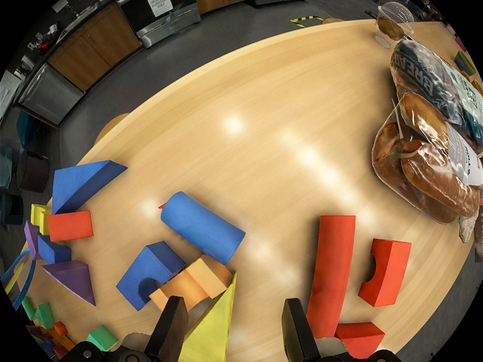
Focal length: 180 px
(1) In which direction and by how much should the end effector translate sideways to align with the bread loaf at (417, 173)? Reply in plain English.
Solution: It's 6.9 inches to the right.
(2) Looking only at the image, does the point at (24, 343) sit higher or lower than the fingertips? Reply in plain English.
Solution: In the image, the point at (24, 343) appears lower than the fingertips.
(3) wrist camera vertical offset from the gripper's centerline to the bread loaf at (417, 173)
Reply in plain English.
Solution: I'd say 2.7 inches up.
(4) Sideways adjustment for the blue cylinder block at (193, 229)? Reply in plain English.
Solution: Close to 1.5 inches to the left.
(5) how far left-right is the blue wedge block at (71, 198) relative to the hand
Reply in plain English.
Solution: 9.1 inches to the left.
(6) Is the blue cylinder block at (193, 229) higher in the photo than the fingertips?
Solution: Yes.
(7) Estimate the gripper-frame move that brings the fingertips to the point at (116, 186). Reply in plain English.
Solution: 6.4 inches to the left, 1.6 inches up and 5.0 inches forward, relative to the hand.
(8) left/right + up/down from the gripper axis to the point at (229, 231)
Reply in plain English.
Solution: That's 0.2 inches to the left and 0.5 inches up.
